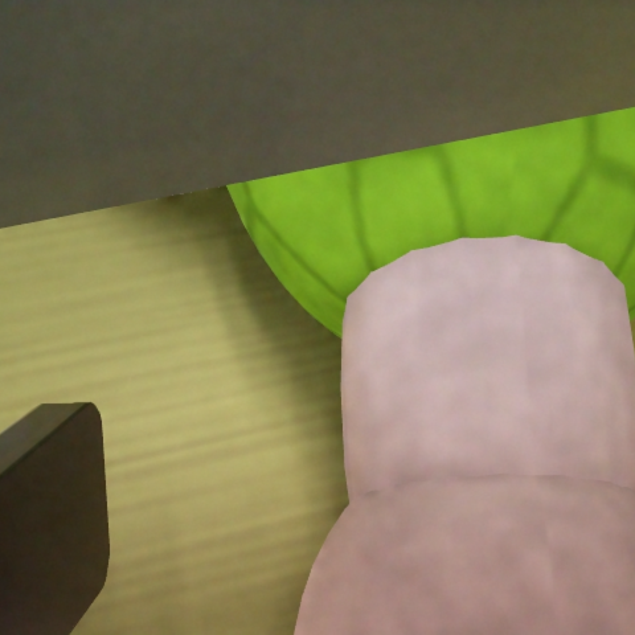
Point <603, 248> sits 5.2 cm from the gripper's fingertips.
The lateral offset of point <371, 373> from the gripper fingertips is 1.4 cm left.
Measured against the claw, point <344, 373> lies left.
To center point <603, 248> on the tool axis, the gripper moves 2.3 cm right and 2.0 cm up.
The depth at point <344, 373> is 16.9 cm.
